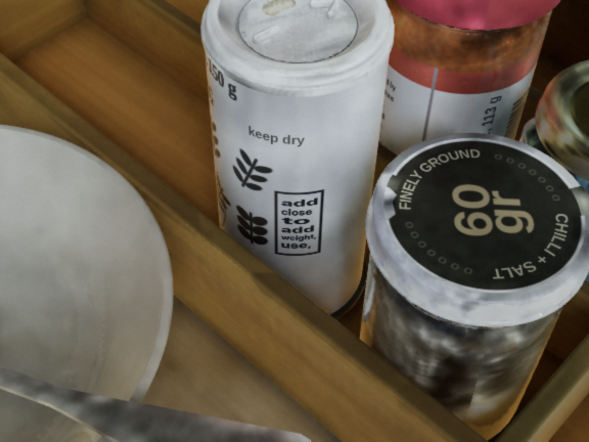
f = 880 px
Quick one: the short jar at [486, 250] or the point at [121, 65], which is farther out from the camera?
the point at [121, 65]
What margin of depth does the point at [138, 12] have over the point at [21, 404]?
roughly 7.8 cm
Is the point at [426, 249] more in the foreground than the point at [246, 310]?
yes
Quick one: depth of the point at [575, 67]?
roughly 25.8 cm
